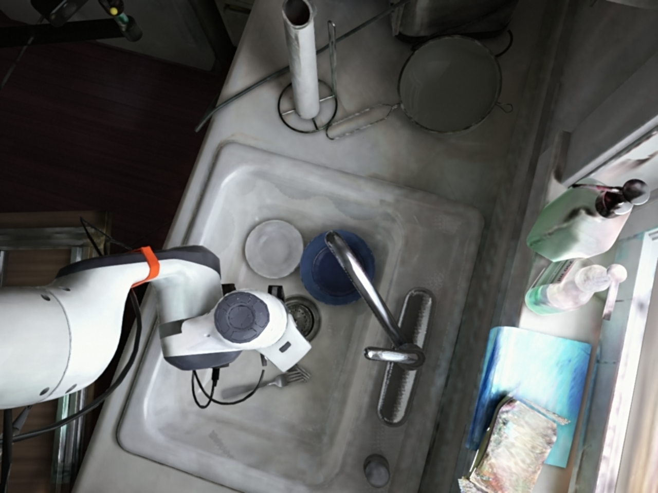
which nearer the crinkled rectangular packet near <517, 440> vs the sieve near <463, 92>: The crinkled rectangular packet.
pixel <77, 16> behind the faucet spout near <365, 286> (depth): 99.4 cm.
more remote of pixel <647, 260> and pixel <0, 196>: Pixel <0, 196>.
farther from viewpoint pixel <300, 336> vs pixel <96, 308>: Pixel <300, 336>.
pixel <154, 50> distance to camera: 183.3 cm.
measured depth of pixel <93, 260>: 51.5 cm.
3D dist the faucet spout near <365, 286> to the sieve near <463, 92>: 47.0 cm.
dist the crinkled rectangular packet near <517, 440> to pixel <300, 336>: 34.0 cm.
